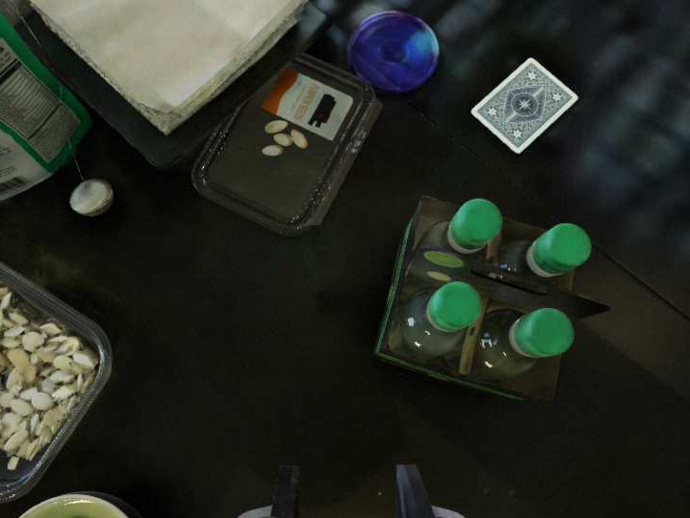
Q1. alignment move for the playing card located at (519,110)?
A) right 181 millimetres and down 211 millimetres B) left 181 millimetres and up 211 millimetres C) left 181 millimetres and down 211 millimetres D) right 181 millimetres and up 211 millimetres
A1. D

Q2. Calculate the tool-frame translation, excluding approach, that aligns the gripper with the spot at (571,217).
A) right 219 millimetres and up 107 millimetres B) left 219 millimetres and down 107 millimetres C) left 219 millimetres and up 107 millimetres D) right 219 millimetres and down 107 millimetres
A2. A

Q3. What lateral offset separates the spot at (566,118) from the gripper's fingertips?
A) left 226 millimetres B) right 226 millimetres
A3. B

